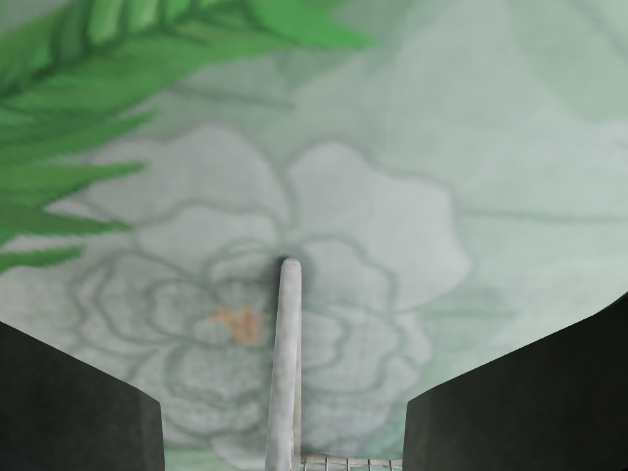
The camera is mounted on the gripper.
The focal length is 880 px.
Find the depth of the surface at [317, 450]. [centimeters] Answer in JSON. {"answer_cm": 20.1}
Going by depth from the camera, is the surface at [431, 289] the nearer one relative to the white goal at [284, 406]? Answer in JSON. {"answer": false}
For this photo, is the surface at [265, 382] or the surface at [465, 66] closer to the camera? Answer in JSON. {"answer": "surface at [465, 66]"}
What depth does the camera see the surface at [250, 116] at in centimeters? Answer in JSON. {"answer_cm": 14.7}
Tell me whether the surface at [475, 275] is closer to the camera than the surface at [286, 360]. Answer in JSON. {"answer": false}
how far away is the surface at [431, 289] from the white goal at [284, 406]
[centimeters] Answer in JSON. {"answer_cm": 4.6}
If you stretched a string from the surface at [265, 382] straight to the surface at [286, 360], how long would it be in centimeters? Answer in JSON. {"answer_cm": 4.8}
